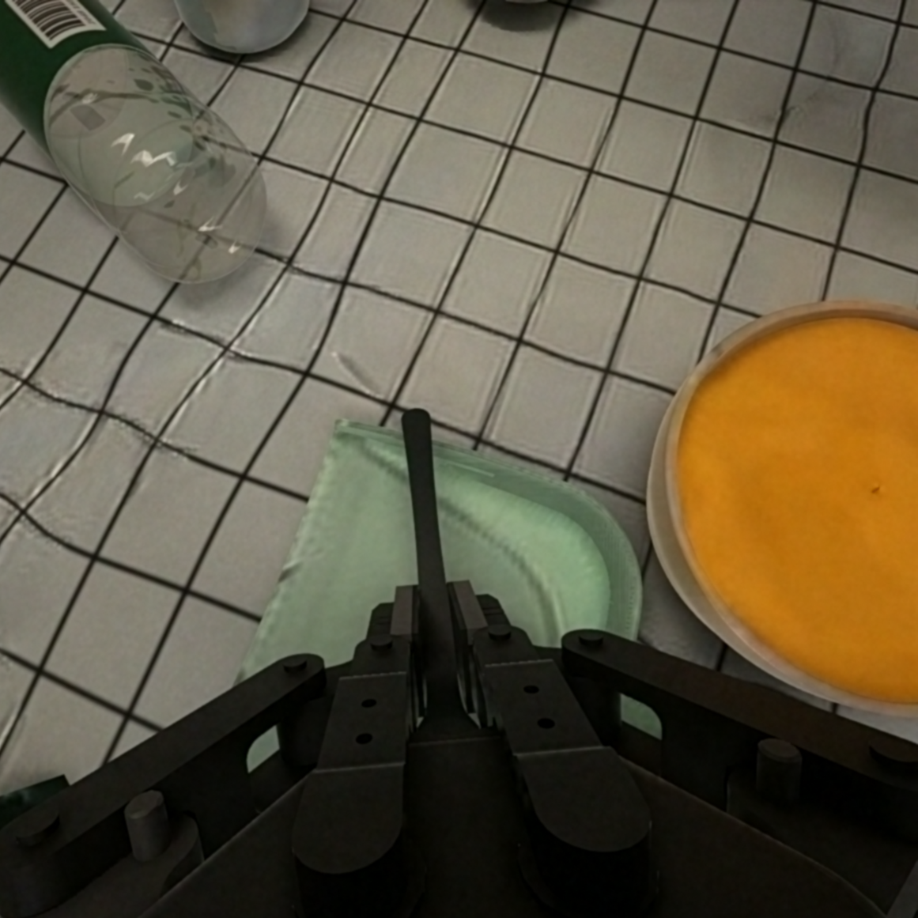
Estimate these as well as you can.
Query: Tell me the sideways distance I'd have to cover to line up with the clear bottle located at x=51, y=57. No need to be exact. Answer in a sentence.
Result: That's 14 cm left.
Query: I'd like to know the vertical offset, gripper frame, from my fingers' line to the clear bottle. No need to be exact. Tell me briefly.
Result: Roughly 19 cm up.
Query: how far forward along the gripper's axis is the clear bottle relative to the finger tips
No need to be exact. Tell me briefly.
Result: Approx. 7 cm.
